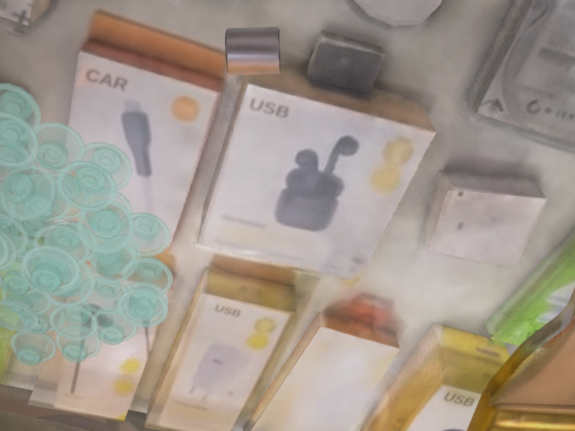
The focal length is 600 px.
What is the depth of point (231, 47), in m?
0.126
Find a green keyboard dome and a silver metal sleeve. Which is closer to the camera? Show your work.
Green keyboard dome: at (25, 346), depth ≈ 18.1 cm
Silver metal sleeve: at (249, 52), depth ≈ 12.7 cm
Compare the depths: 12.7 < 18.1
Closer to the camera: silver metal sleeve
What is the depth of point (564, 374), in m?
0.188
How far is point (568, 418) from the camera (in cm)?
19.7
